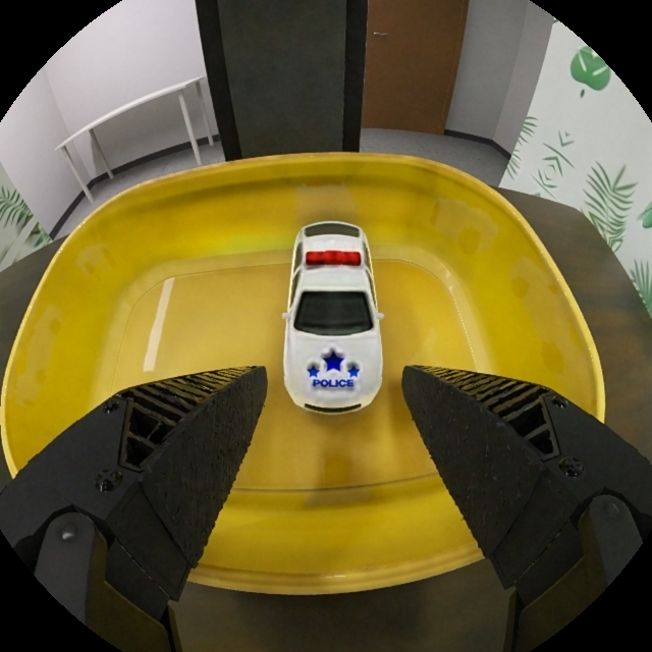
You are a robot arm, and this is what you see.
How far past the fingertips, in the pointing direction, is the spot at <610, 331>? Write numbers in words. forty millimetres
Should the gripper go up or down in the onboard camera view so it's aimed squarely at the spot at <148, 231>? up
my fingertips and the spot at <384, 286>, less than 200 millimetres apart? Yes or no? yes
Lateral offset, tool tip to the spot at <148, 231>? Write numbers in words. left: one hundred fifteen millimetres
In the wrist image, what vertical offset does the spot at <610, 331> have from the end effector's pointing axis? Write numbers in words. up: six millimetres
How far forward of the tool tip is the spot at <148, 231>, along the tool axis? Write numbers in words. fifty millimetres
